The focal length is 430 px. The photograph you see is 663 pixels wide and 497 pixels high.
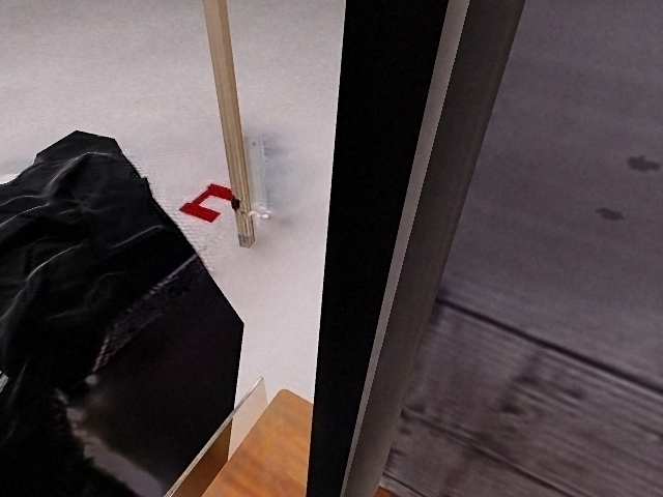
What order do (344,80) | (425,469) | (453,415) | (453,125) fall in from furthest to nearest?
(425,469), (453,415), (453,125), (344,80)

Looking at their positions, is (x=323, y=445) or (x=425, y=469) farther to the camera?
(x=425, y=469)

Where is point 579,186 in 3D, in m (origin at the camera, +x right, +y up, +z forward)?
(0.038, 0.009, 0.065)

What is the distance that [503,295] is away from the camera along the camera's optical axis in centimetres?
8.5

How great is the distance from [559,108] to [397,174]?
0.044 m

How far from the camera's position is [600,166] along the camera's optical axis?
0.204ft

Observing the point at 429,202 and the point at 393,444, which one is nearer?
the point at 429,202

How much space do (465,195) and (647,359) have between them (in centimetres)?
4.4

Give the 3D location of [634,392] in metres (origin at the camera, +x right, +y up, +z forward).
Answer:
(0.058, -0.028, 0.083)

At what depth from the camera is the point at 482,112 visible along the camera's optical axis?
0.060 m

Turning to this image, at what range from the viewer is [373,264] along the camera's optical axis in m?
0.036

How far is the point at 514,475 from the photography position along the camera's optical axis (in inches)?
4.74

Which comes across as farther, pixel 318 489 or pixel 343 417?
pixel 318 489

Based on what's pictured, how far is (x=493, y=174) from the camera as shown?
7.1cm

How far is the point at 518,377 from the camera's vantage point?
0.097m

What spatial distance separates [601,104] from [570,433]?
0.251 feet

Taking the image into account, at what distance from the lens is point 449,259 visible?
0.087 m

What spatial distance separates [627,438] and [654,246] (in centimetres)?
5.0

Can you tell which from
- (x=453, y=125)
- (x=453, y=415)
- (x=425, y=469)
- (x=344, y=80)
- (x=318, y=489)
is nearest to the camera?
(x=344, y=80)

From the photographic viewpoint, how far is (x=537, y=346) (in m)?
0.088

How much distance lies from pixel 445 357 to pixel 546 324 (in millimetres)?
28

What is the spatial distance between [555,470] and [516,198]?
0.261 ft

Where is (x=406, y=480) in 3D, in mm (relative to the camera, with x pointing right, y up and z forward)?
(28, -86, 159)
